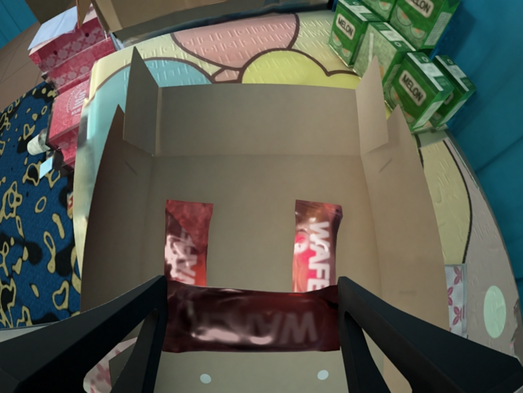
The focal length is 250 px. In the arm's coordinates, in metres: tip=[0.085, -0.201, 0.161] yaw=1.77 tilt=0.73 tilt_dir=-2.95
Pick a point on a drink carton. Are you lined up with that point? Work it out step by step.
Drink carton: at (421, 87)
Spot straight below the gripper: (255, 286)
Offset right in the image ≈ 0.155 m
Offset up in the image ≈ 0.163 m
Image right, in the arm's axes = (cos(yaw), sin(yaw)) = (cos(1.77), sin(1.77)) = (-0.198, 0.980)
Image up, in the arm's axes = (-sin(yaw), cos(yaw)) = (-0.980, -0.198)
Move = offset right × image right + offset up × image up = 0.155 × (-0.198, 0.980) + 0.163 × (-0.980, -0.198) = (-0.190, 0.120) m
Target = tip + move = (0.085, -0.201) + (-0.190, 0.120) = (-0.105, -0.081) m
Distance to move = √((-0.190)² + 0.120²) = 0.225 m
Lined up (within 0.02 m)? 0.225 ≥ 0.02, so no
